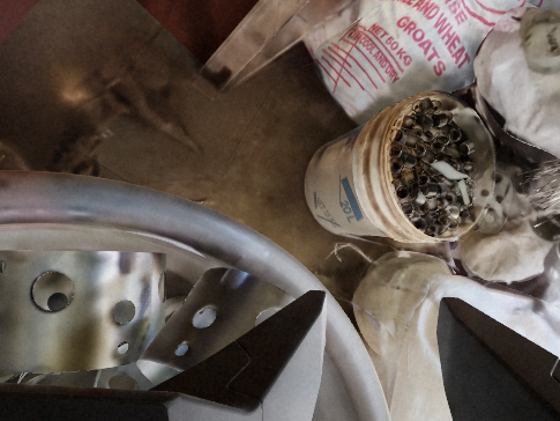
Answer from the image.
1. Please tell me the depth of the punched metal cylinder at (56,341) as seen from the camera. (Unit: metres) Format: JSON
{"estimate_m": 0.28}
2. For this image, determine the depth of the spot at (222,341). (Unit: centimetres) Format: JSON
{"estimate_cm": 26}
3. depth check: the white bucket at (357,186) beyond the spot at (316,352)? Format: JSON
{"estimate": true}
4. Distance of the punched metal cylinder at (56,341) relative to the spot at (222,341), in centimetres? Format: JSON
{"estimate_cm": 10}
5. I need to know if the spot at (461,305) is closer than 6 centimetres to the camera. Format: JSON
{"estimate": false}
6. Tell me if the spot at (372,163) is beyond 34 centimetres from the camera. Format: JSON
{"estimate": true}
